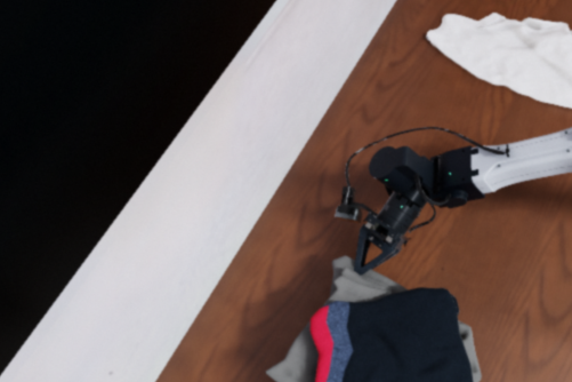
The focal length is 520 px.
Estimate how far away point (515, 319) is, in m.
0.929
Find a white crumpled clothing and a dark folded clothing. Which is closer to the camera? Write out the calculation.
White crumpled clothing: pixel (566, 55), depth: about 114.1 cm
Dark folded clothing: pixel (419, 358), depth: about 74.3 cm
Comparison: 74.3 < 114.1
Closer to the camera: dark folded clothing
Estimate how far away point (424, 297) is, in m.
0.801
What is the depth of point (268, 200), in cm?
109.2
